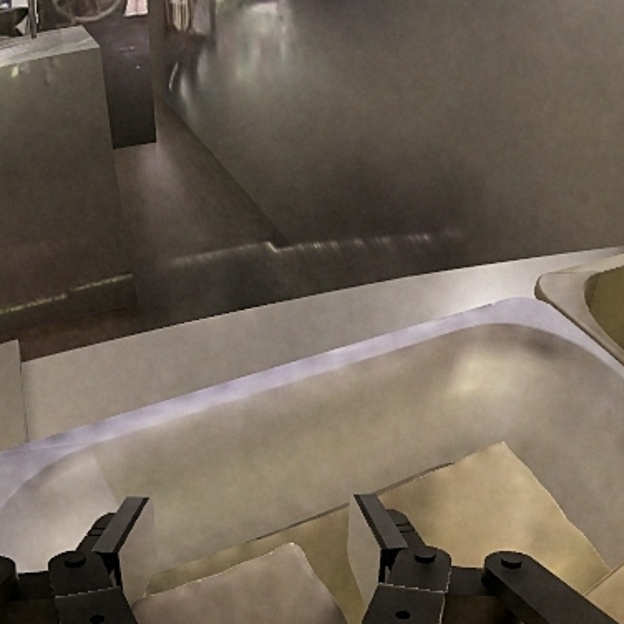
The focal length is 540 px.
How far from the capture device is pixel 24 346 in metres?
1.559

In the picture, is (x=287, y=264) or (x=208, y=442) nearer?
(x=208, y=442)

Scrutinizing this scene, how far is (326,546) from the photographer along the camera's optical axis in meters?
0.163

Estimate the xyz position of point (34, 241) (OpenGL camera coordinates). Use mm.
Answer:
(-781, 218, -1390)

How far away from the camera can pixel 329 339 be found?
39.7 centimetres

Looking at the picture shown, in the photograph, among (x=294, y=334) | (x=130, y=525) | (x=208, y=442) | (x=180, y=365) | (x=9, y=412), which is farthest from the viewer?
(x=294, y=334)

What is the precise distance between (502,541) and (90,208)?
4.824 feet

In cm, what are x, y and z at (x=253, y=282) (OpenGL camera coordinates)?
(-20.8, 10.4, -191.0)

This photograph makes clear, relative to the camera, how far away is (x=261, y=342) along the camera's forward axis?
15.29 inches

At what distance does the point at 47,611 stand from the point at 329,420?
0.163 metres

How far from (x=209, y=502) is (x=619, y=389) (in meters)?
0.201

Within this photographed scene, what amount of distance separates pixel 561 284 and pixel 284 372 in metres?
0.175

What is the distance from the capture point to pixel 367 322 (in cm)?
41.7

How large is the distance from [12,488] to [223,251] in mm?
1956

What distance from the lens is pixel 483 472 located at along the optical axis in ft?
0.635

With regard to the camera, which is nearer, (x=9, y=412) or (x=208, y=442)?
(x=208, y=442)

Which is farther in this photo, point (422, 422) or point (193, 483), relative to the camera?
point (422, 422)

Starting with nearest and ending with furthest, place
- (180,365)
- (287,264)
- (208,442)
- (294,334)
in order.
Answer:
(208,442)
(180,365)
(294,334)
(287,264)

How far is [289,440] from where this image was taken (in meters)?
0.233

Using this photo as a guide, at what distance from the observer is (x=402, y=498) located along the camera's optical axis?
181 millimetres

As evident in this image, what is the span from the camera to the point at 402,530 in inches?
5.09

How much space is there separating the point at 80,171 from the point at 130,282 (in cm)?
39.7

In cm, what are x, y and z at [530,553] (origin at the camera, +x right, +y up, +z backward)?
(7.8, -8.1, -16.5)
